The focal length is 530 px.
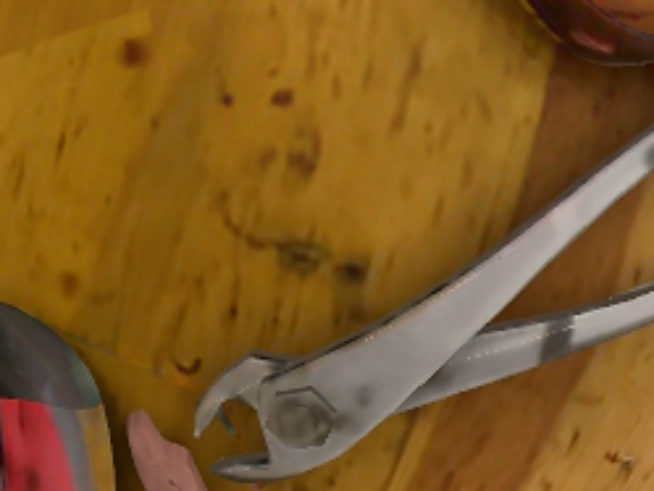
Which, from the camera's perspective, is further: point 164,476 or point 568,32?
point 164,476

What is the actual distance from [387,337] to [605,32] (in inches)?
3.02

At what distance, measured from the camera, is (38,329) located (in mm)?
115

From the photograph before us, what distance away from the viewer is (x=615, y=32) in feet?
0.298

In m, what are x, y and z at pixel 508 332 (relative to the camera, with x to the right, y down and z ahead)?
(0.039, 0.019, 0.109)

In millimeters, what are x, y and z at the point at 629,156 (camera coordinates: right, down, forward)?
(65, -17, 99)

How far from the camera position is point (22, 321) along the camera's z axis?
4.54 inches

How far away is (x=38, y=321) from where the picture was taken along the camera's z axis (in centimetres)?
11.7

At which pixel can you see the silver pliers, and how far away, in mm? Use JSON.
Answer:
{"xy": [287, 387], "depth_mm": 110}

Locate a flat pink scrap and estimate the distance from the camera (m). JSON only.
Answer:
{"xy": [169, 484], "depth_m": 0.119}

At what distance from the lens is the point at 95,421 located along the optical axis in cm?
11.1

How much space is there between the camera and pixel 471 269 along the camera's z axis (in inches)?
4.13

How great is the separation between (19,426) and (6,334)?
0.024 m

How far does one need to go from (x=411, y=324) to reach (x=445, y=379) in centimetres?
1.7

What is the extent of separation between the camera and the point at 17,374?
114 millimetres

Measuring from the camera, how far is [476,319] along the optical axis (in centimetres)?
10.6
